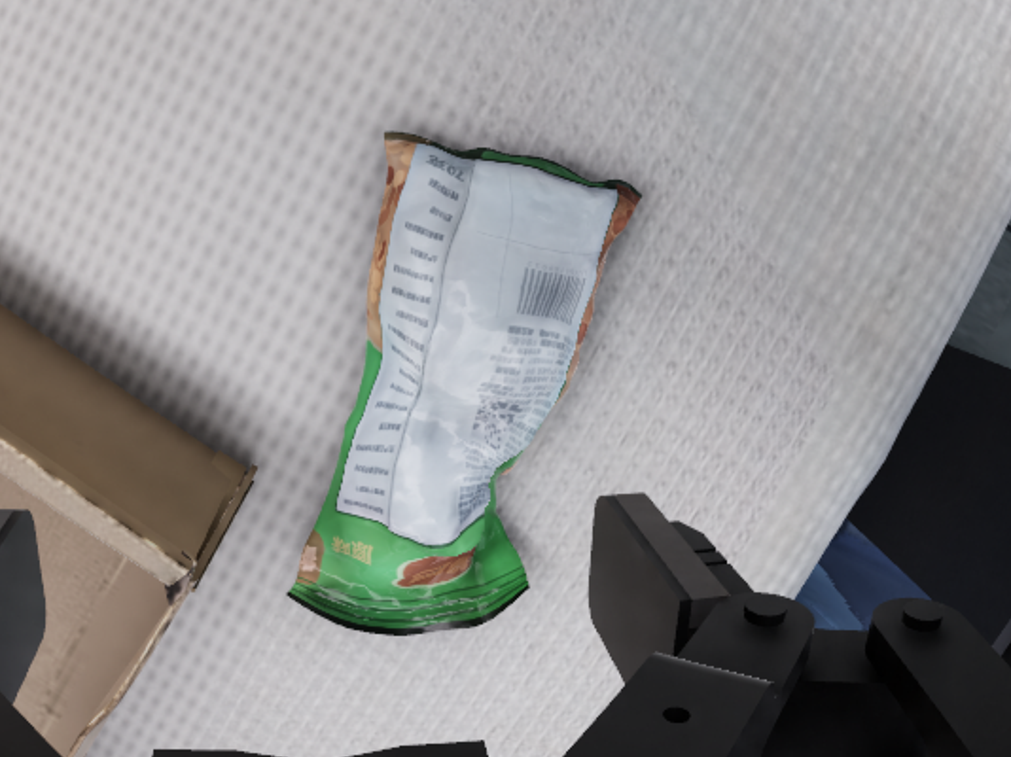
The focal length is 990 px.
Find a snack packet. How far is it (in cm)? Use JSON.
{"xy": [464, 307], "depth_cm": 36.8}
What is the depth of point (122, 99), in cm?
41.2
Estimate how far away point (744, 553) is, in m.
0.412
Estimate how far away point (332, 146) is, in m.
0.406
